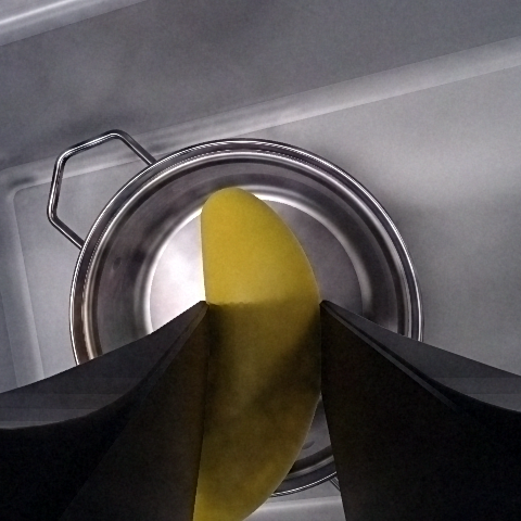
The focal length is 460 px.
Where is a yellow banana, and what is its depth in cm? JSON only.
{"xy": [275, 294], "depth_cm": 9.9}
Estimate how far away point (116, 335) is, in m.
0.15
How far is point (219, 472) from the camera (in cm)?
9.9
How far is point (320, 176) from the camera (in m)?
0.13
